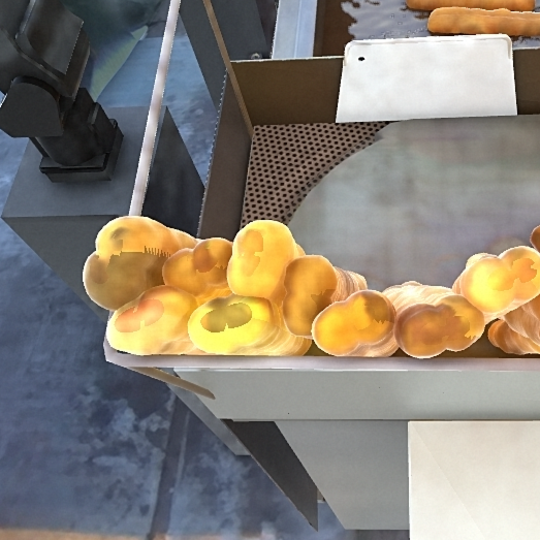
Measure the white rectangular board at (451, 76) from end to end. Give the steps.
Actual size ≈ 16.1 cm
Edge pixels: (340, 82), (514, 74)
Size in pixels = √((514 - 340)² + (82 - 74)²) = 174 px
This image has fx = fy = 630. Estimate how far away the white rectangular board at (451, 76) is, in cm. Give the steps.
Depth = focal length · actual size / size in pixels = 630 · 16.1 / 174 = 58.3 cm
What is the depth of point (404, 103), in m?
0.617
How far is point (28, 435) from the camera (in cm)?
146.7
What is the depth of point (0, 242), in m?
1.762
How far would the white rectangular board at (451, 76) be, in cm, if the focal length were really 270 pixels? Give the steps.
Depth = focal length · actual size / size in pixels = 270 · 16.1 / 174 = 25.0 cm
